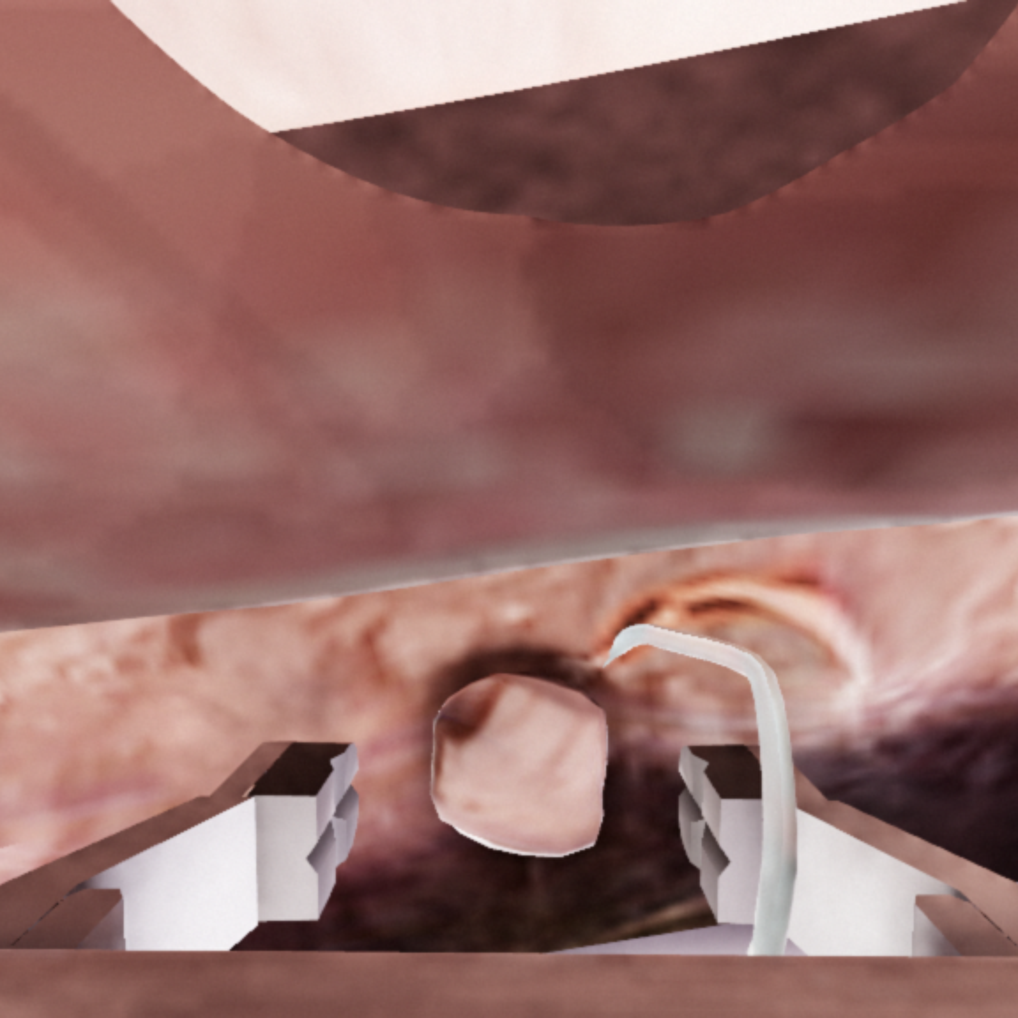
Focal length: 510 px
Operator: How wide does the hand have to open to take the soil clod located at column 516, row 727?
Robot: Approximately 32 mm.
